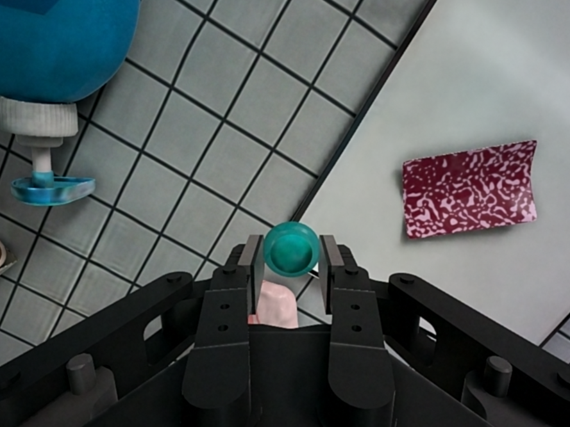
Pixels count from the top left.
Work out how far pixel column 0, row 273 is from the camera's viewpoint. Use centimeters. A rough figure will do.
24
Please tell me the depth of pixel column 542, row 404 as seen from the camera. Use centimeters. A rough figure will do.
7
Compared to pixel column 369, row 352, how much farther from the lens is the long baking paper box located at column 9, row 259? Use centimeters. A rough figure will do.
17
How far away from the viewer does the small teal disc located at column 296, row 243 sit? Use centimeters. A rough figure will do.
15
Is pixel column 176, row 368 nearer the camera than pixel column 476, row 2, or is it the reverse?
pixel column 176, row 368
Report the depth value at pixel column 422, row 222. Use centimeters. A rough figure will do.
22
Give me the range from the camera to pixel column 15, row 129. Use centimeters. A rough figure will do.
16
